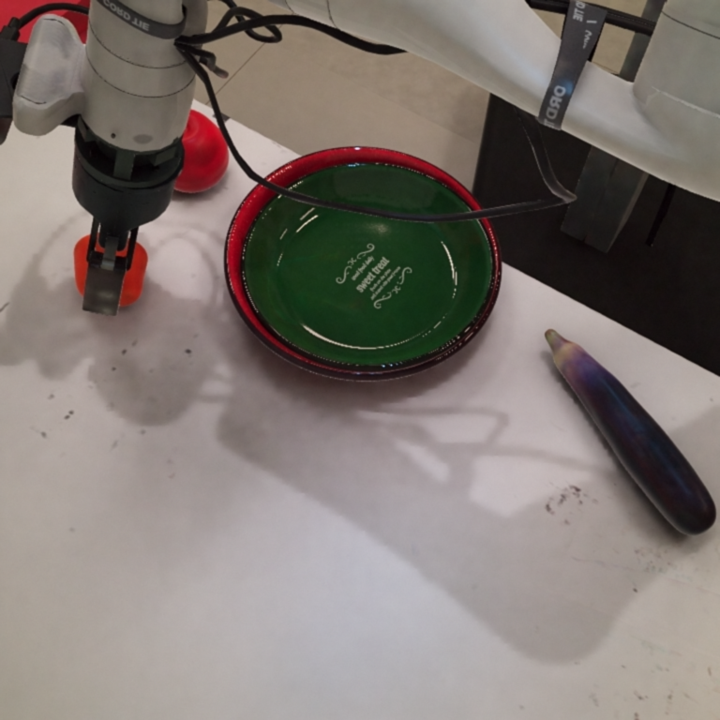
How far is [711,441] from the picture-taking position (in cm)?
81.4

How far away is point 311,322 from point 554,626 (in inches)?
12.78

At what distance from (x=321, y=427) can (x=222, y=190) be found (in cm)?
26.7

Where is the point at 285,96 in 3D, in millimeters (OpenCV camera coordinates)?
(-133, -472, 1703)

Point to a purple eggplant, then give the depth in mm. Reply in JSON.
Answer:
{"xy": [697, 510], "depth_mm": 737}

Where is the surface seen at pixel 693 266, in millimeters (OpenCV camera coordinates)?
(495, -139, 1415)

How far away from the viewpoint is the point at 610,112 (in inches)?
16.58

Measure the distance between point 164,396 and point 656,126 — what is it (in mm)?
517

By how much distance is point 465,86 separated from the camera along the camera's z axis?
1732 mm

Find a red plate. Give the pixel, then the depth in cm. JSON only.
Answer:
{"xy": [247, 218], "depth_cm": 86.4}

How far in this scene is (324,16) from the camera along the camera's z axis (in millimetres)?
473

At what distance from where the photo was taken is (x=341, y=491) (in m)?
0.778

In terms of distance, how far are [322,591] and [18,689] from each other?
233mm

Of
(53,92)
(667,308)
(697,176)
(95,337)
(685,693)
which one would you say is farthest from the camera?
(667,308)

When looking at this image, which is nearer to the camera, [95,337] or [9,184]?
[95,337]

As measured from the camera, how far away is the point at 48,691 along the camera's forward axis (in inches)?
27.37

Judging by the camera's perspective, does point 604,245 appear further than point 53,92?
Yes

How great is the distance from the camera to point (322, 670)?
71.0 centimetres

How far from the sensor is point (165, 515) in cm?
76.2
